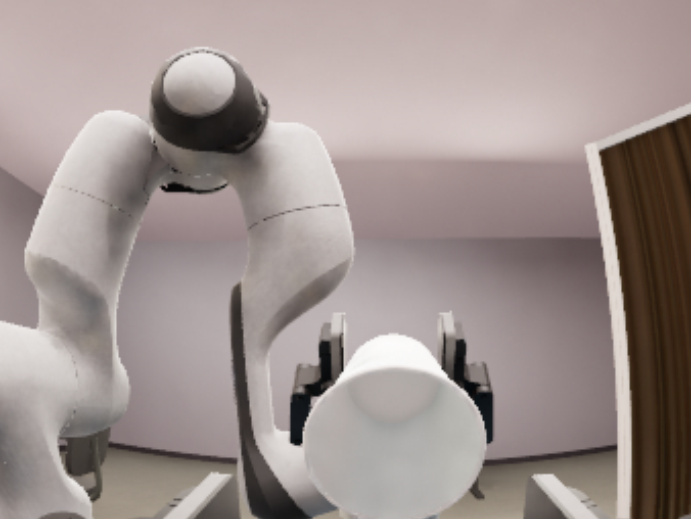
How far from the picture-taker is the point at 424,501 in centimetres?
18.1

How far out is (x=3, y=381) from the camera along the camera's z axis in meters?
0.296

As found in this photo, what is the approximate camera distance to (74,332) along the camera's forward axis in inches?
16.28

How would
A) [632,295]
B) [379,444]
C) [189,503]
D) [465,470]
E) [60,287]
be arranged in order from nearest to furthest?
1. [189,503]
2. [465,470]
3. [379,444]
4. [60,287]
5. [632,295]

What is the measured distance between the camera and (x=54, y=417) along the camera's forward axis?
1.142ft

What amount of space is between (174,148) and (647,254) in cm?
111.6

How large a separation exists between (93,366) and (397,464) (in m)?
0.346

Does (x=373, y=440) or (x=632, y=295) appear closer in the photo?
(x=373, y=440)

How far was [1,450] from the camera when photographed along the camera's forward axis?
0.297 metres

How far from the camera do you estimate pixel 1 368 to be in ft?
0.975

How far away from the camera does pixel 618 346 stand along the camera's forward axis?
1.029m

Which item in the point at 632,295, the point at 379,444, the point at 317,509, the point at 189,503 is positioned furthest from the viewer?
the point at 632,295

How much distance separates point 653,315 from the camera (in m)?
0.968

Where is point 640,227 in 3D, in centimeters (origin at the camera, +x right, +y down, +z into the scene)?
(77.3, -8.2, 103.1)

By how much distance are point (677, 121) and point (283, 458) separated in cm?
121.9

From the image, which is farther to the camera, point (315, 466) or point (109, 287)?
point (109, 287)

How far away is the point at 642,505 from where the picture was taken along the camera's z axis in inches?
34.38

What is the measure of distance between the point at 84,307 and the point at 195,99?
0.225 metres

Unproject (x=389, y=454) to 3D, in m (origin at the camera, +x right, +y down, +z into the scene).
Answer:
(0.022, 0.102, 0.225)

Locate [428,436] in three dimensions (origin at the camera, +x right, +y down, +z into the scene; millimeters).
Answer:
(43, 94, 229)

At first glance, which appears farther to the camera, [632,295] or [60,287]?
[632,295]

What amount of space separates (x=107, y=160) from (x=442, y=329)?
35.5 cm

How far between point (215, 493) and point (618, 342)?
1193 mm
